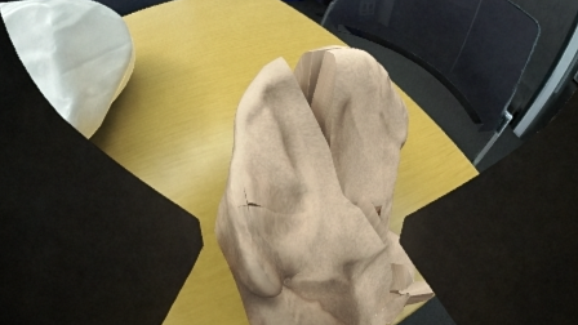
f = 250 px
left-right and up-down from the gripper axis to pixel x=191, y=132: Left by 110 millimeters, up by 5 millimeters.
pixel x=38, y=59 alignment move from the gripper axis: Left by 201 millimeters, up by 93 millimeters.
forward end effector travel left to pixel x=38, y=59: 57 millimeters.
